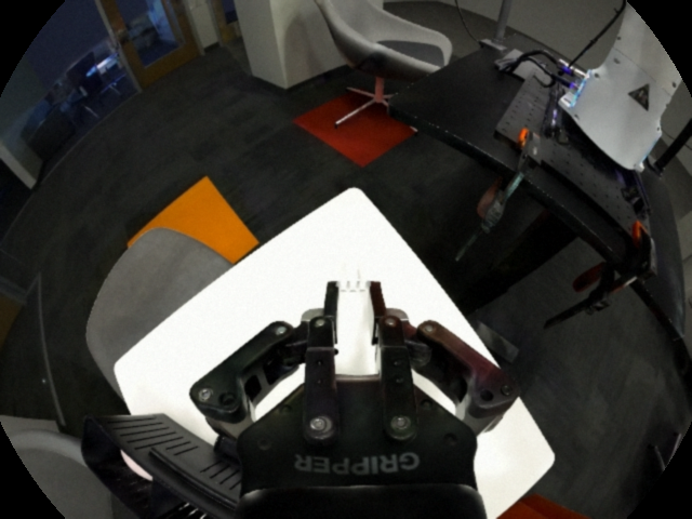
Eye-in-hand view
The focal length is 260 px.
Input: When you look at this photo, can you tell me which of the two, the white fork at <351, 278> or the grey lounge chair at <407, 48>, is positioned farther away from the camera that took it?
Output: Farther: the grey lounge chair
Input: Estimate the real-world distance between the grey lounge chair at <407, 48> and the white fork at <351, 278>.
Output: Straight line: 62.7 in.
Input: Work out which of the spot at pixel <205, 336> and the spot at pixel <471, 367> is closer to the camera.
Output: The spot at pixel <471, 367>, it seems.
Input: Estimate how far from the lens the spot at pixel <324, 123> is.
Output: Its depth is about 55.8 in.
